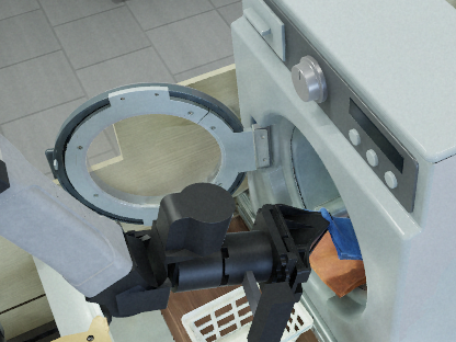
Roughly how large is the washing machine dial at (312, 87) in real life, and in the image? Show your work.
Real size ≈ 4.5 cm
Endpoints: (299, 62), (320, 102)
Size in pixels = √((320 - 299)² + (102 - 62)²) = 45 px
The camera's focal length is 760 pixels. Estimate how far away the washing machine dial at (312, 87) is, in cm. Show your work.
Depth = focal length · real size / size in pixels = 760 · 4.5 / 45 = 76.0 cm
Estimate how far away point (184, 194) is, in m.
0.758
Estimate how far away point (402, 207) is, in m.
0.699
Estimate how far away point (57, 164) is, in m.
0.945
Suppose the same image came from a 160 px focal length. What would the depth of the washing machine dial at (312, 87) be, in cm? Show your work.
Depth = focal length · real size / size in pixels = 160 · 4.5 / 45 = 16.0 cm
